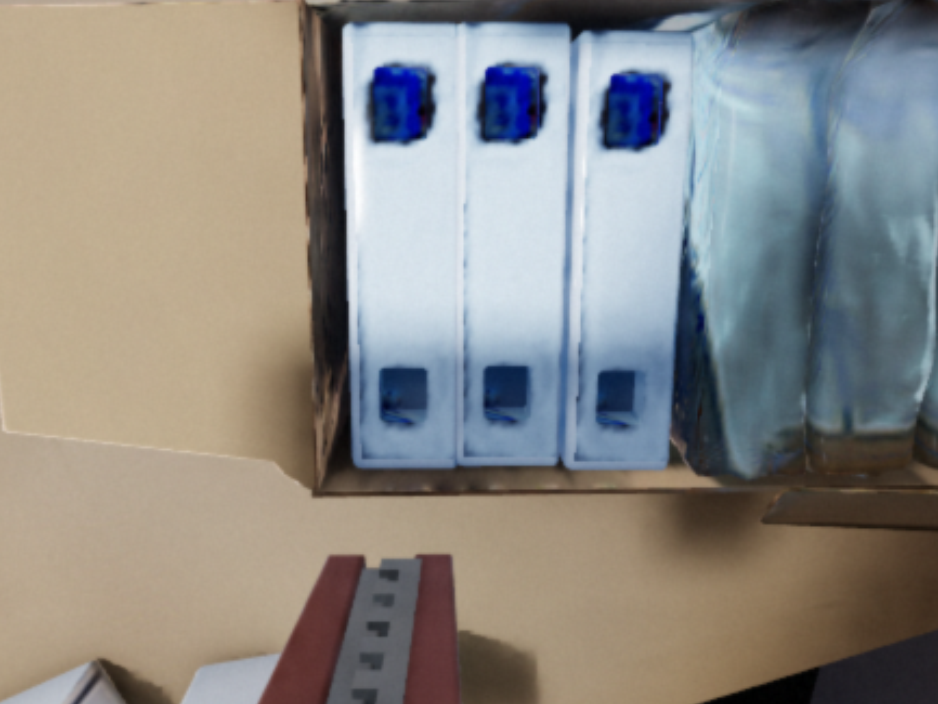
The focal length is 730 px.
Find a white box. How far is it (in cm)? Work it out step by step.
Location: (417, 432)
Opposite edges: (400, 21), (400, 467)
Apparent span = 467 - 21 = 446 px
Physical span: about 8.4 cm
Distance from the camera = focal length * physical span / apparent span = 730 * 8.4 / 446 = 13.7 cm
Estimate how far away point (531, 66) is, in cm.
13.3
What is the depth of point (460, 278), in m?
0.140
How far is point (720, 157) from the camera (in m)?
0.137
